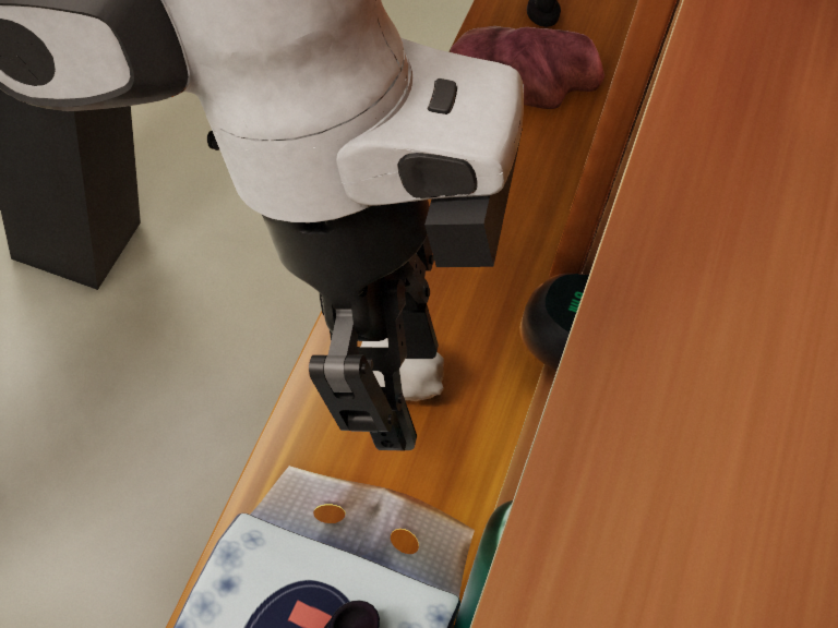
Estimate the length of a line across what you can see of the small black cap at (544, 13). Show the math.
Real span: about 2.8 cm
Opposite edges: (527, 13), (560, 13)
Apparent span = 560 - 527 = 33 px
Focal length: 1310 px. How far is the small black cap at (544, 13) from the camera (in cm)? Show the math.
Distance = focal length * real span / apparent span = 1310 * 2.8 / 33 = 111.2 cm
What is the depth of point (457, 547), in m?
0.79
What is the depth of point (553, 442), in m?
0.45
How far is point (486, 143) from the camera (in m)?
0.53
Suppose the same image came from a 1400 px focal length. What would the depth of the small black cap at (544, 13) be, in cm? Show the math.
Distance = focal length * real span / apparent span = 1400 * 2.8 / 33 = 118.8 cm
